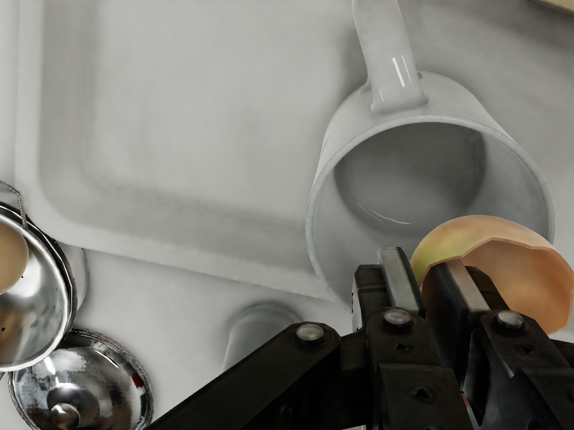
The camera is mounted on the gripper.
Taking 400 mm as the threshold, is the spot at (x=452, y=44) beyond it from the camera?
no
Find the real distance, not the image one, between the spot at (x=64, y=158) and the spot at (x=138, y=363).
132 mm
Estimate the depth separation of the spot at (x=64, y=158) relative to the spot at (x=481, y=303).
164 mm
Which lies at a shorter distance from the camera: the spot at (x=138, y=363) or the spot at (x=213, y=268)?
the spot at (x=213, y=268)
